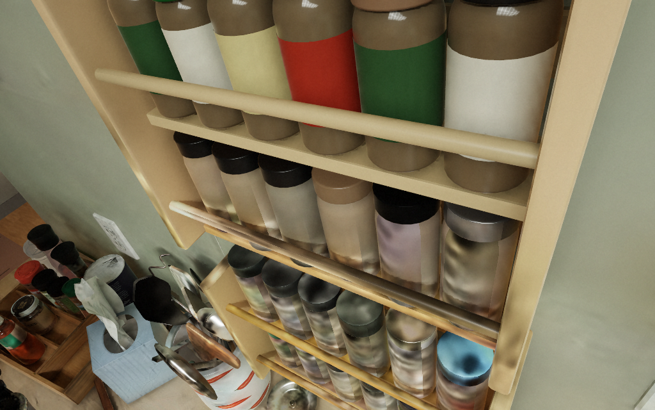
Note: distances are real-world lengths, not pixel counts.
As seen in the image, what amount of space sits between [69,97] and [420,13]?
0.55 metres

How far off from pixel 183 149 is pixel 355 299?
7.92 inches

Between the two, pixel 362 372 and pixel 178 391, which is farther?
pixel 178 391

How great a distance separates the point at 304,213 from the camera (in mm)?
324

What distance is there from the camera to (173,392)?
82.9 cm

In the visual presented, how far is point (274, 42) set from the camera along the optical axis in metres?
0.24

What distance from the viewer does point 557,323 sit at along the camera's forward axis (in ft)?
1.13

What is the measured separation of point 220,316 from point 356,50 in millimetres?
390

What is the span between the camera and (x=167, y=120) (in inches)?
13.11

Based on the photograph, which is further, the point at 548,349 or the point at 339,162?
the point at 548,349

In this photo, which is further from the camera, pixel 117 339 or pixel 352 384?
pixel 117 339

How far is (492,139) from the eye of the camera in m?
0.17

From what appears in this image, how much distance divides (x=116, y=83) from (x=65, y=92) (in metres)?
0.34

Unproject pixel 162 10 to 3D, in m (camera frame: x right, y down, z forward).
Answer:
(-0.098, -0.116, 0.253)

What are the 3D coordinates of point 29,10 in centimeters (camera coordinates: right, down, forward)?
(-33.2, -21.6, 47.2)

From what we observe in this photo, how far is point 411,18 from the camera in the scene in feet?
0.59

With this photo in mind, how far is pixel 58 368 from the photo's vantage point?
2.926 feet
